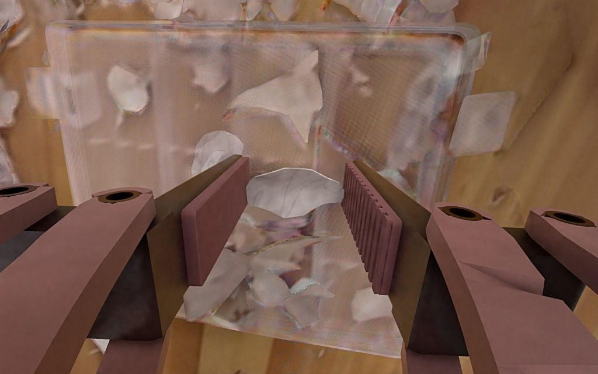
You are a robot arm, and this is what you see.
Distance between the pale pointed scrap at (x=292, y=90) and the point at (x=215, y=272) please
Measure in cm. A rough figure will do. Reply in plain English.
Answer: The point at (x=215, y=272) lies at a distance from the pale pointed scrap at (x=292, y=90) of about 10cm.
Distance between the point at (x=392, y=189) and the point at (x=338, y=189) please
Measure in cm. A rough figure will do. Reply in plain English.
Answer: The point at (x=338, y=189) lies at a distance from the point at (x=392, y=189) of about 4cm.
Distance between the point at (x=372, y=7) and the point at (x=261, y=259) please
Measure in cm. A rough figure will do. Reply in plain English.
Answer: The point at (x=261, y=259) lies at a distance from the point at (x=372, y=7) of about 12cm.
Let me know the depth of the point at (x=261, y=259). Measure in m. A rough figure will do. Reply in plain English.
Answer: Seen from the camera, the point at (x=261, y=259) lies at a depth of 0.13m.
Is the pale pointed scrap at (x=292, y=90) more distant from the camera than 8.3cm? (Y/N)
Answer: Y
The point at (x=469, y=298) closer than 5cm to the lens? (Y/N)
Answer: Y
